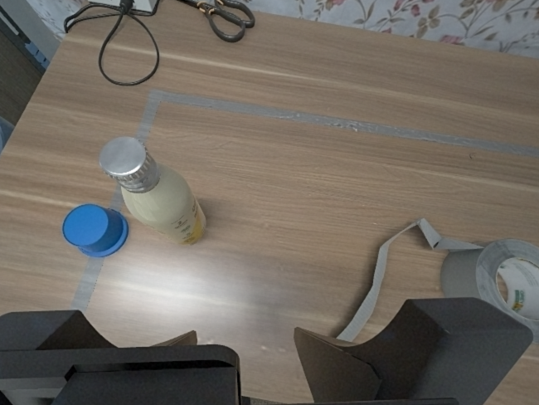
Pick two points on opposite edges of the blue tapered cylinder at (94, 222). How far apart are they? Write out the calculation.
Actual size ≈ 6.4 cm
Edge pixels: (85, 249), (100, 205)
Apparent size = √((100 − 85)² + (249 − 205)²) = 46 px
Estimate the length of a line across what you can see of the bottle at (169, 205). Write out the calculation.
Actual size ≈ 5.9 cm
Edge pixels: (144, 224), (191, 189)
Apparent size = √((191 − 144)² + (224 − 189)²) = 59 px
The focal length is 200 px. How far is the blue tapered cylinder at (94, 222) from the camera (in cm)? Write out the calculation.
Depth = focal length × actual size ÷ apparent size = 200 × 6.4 ÷ 46 = 27.8 cm
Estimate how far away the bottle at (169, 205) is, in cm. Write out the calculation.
Depth = focal length × actual size ÷ apparent size = 200 × 5.9 ÷ 59 = 20.0 cm
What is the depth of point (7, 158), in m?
0.331
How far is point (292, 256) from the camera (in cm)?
30.9
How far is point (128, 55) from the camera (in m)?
0.394
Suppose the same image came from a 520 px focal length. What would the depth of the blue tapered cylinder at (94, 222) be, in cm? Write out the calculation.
Depth = focal length × actual size ÷ apparent size = 520 × 6.4 ÷ 46 = 72.3 cm
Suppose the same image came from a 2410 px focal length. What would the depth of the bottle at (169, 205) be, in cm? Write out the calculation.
Depth = focal length × actual size ÷ apparent size = 2410 × 5.9 ÷ 59 = 241.0 cm
